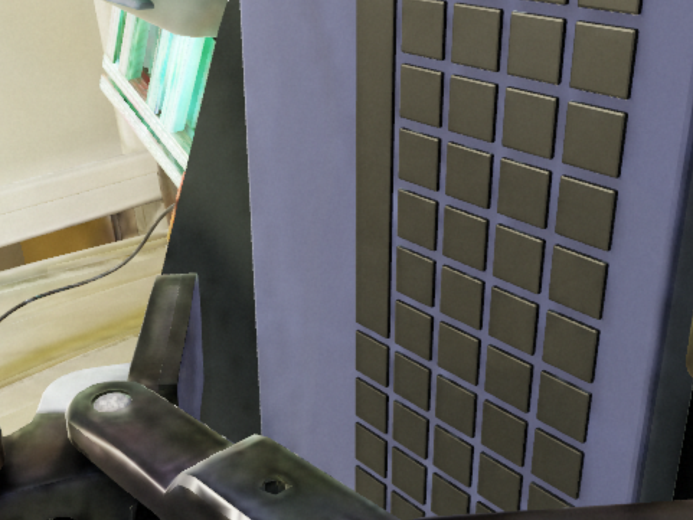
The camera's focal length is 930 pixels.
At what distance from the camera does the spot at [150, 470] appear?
The camera sees the spot at [150, 470] at a depth of 99 mm.
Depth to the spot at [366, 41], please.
The image puts the spot at [366, 41] at a depth of 275 mm.
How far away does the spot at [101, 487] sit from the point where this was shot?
The spot at [101, 487] is at a depth of 109 mm.
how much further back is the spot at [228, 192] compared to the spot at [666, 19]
From the camera, the spot at [228, 192] is more distant than the spot at [666, 19] by 200 mm.
